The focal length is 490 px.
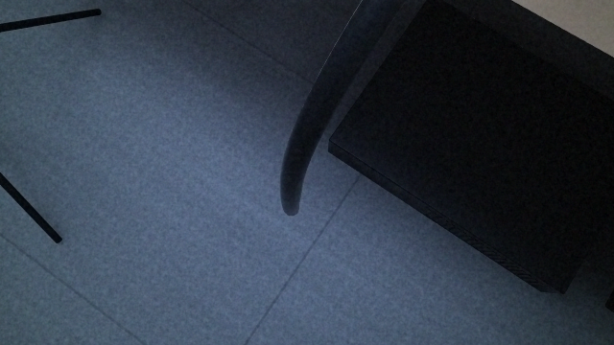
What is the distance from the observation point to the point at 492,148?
0.880 meters

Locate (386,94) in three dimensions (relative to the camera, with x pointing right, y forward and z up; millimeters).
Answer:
(146, 903, 144)

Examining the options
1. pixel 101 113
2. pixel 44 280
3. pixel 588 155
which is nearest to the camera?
pixel 588 155

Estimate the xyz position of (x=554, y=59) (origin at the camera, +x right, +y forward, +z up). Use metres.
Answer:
(0.509, 1.004, 0.231)

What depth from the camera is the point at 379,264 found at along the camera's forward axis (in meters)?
0.931

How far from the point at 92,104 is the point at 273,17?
417 mm

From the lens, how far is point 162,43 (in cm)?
102.9

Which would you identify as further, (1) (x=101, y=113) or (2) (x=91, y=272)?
(1) (x=101, y=113)

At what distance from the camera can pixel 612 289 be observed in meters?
0.914

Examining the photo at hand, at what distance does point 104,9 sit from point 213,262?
0.591m

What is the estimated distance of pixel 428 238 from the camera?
939mm

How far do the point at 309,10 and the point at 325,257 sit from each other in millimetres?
518

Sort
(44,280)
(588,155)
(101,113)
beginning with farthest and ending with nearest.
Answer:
(101,113) → (44,280) → (588,155)

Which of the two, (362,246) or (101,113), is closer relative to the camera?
(362,246)

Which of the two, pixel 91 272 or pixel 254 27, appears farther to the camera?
pixel 254 27

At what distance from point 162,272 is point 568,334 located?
76.6 centimetres

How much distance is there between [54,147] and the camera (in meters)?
0.990

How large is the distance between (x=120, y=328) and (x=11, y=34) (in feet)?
2.161

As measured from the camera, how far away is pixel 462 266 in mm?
927

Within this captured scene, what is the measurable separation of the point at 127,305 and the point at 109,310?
33 mm

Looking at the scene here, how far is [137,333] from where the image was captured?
0.916m

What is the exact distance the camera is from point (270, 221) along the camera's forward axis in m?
0.951

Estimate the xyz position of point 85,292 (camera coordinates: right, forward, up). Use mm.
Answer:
(-422, 932, -230)
